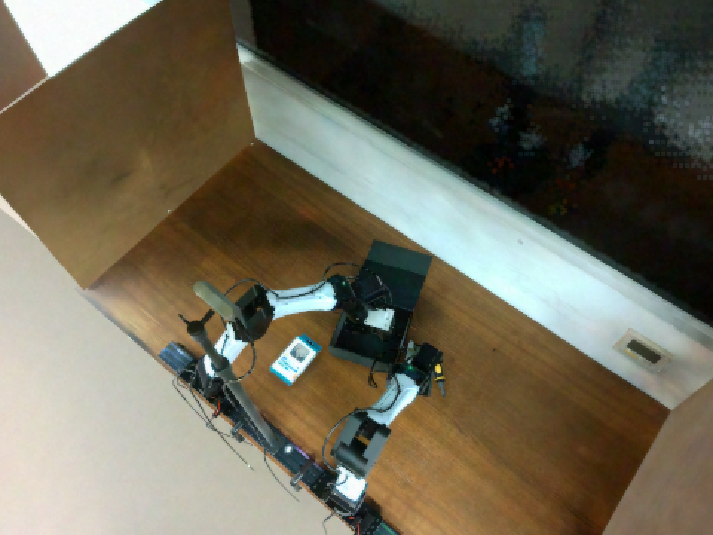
As the crow flies, the surface at (468, 336) to the surface at (104, 146) is 1.17m.
Out of the surface at (104, 146) and the surface at (277, 183), the one further from the camera is the surface at (277, 183).
The distance between the camera and the surface at (392, 161) comes out to 1.82m.
The camera depth at the surface at (190, 43) is 1.76m.
Ranking the surface at (192, 3) and the surface at (468, 336) by depth, the farther comes out as the surface at (468, 336).
The segment joining the surface at (277, 183) and the surface at (190, 43) has a length of 0.58m.
The z-distance from the camera to the surface at (413, 345) is 1.71m.
